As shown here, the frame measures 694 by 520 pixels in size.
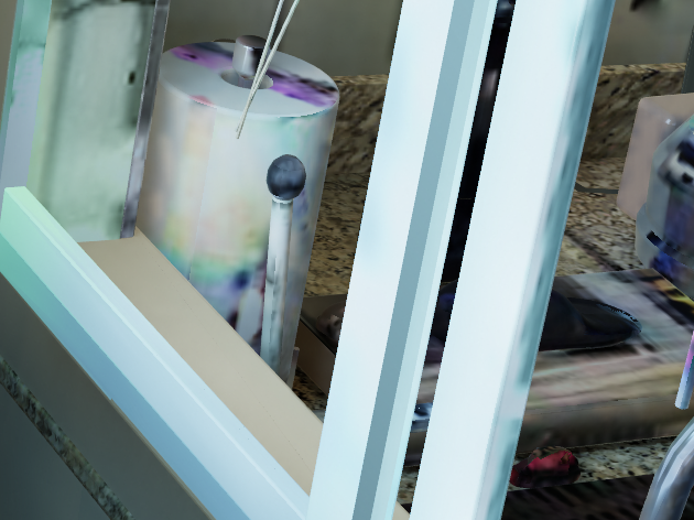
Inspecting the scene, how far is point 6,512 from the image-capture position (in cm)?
270.2

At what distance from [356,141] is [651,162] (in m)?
0.299

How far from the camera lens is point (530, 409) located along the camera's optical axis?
2648mm

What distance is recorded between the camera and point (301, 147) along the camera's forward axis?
8.154ft

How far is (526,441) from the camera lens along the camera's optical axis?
265.8cm

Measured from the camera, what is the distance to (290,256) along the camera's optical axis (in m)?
2.533

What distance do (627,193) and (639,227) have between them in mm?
93

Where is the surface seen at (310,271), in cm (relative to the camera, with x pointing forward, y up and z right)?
(293.5, -1.1, -3.4)

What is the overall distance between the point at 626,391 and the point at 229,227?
1.371ft

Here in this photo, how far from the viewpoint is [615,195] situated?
322.3 centimetres

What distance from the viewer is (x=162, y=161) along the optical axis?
2.499m

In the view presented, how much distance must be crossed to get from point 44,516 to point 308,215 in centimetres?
34.7

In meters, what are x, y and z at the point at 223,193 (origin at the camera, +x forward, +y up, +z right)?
(2.483, 0.052, -0.097)

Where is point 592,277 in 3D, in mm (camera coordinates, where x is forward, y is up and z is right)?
(2911, -16, 226)

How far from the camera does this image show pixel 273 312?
7.835 ft

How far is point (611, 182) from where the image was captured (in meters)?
3.253
